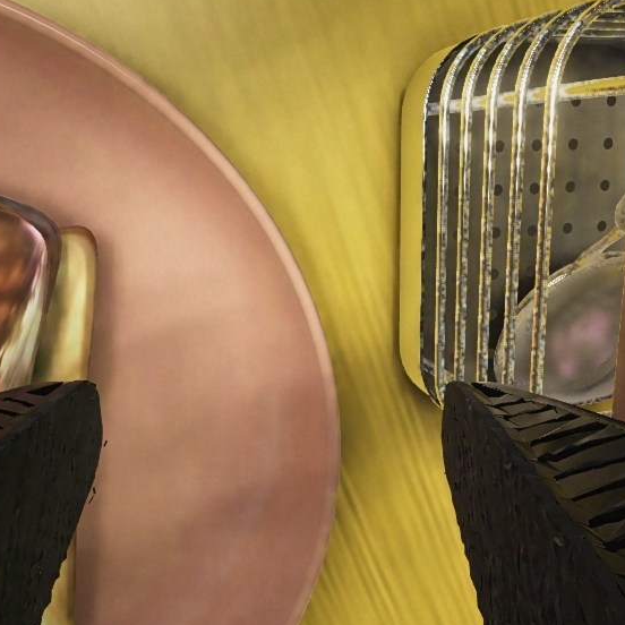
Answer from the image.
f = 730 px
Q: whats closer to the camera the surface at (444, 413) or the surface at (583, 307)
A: the surface at (444, 413)
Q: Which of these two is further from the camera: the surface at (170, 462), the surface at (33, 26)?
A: the surface at (170, 462)
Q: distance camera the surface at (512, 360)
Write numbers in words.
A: one hundred fifty millimetres
